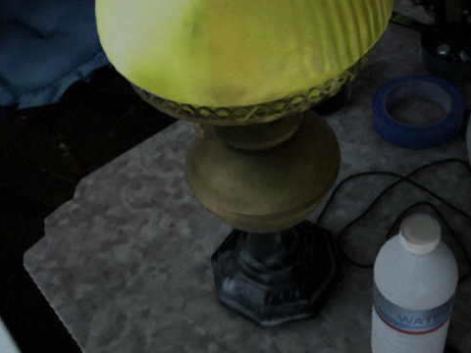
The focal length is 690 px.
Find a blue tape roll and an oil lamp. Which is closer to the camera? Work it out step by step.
Blue tape roll: at (446, 126), depth ≈ 79.8 cm
Oil lamp: at (252, 163), depth ≈ 55.5 cm
Depths: 55.5 < 79.8
Closer to the camera: oil lamp
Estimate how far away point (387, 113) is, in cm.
82.6
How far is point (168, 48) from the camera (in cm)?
41.0
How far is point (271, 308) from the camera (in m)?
0.680
